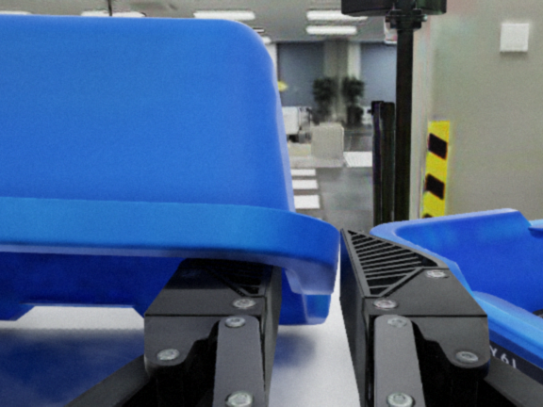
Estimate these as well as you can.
Estimate the real-world distance between the surface at <142, 219> and the surface at <493, 392>. Roughly is fine. Reply in plain English.
I'd say 0.08 metres.
Does the surface at <271, 96> lie beyond 0.08 metres of the camera? (Y/N)
Y
camera to the surface at <181, 31> distance pls
Roughly is fine. Reply in plain English.
Roughly 0.15 metres.
How much distance separates the camera from the surface at <142, 219>? Roughly is fine. Reply in plain English.
Roughly 0.11 metres from the viewpoint.
